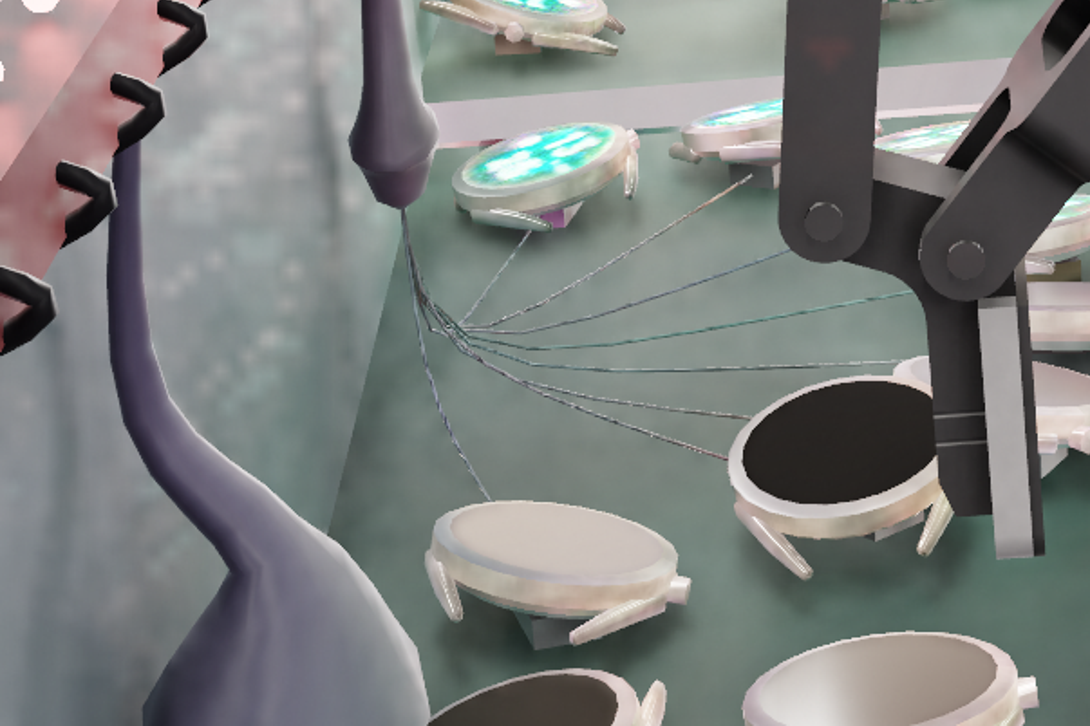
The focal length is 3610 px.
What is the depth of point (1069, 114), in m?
0.46
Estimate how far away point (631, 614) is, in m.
0.66
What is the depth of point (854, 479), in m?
0.68
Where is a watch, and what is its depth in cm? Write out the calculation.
Pixel: (588, 147)
Edge pixels: (455, 209), (636, 149)
Apparent size = sqrt((636 - 455)^2 + (209 - 149)^2) = 191 px
Real size: about 4.8 cm
Depth = focal length * real size / apparent size = 3610 * 4.8 / 191 = 90.7 cm
